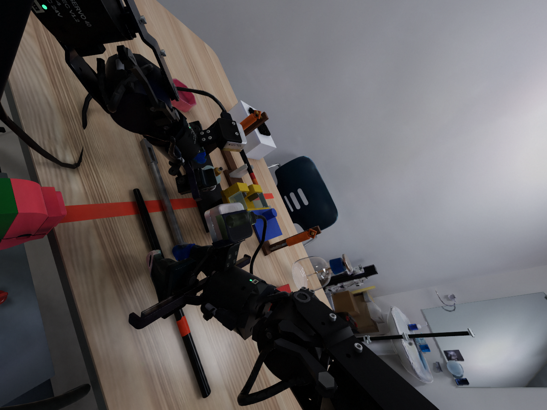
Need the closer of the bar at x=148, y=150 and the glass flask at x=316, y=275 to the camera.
The bar is the nearer one.

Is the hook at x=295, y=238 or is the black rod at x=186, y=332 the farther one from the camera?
That would be the hook.

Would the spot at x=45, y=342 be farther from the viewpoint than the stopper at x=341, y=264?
No

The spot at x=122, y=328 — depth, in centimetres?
21.9 centimetres from the camera.

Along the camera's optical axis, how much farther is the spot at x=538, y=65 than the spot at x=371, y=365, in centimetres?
The gap is 75.3 centimetres.

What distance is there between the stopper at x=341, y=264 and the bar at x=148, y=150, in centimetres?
49.9 centimetres

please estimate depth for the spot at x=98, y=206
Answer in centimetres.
Around 24.9 centimetres.

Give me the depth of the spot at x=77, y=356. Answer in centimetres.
Its depth is about 64.3 centimetres.

